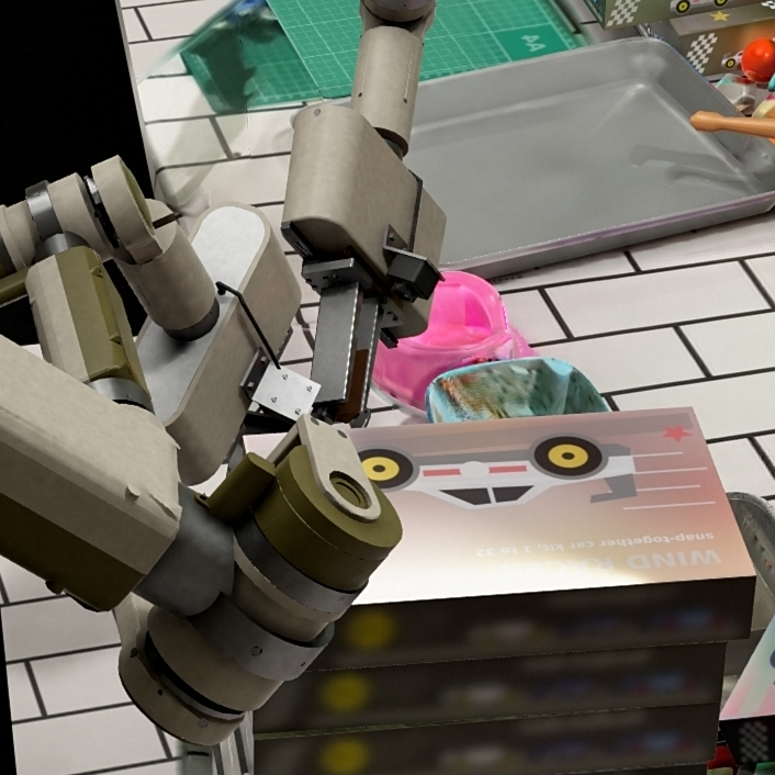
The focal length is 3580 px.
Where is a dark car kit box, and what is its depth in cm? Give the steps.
Position in the image: (516, 736)
Edge pixels: (244, 755), (716, 745)
Size in pixels = sqrt((716 - 244)^2 + (755 - 745)^2) = 472 px
Physical size ≈ 25.1 cm
Distance = focal length * physical size / size in pixels = 3580 * 25.1 / 472 = 190.4 cm
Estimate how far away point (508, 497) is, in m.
1.873
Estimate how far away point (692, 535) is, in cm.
184.9
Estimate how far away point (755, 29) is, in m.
2.812
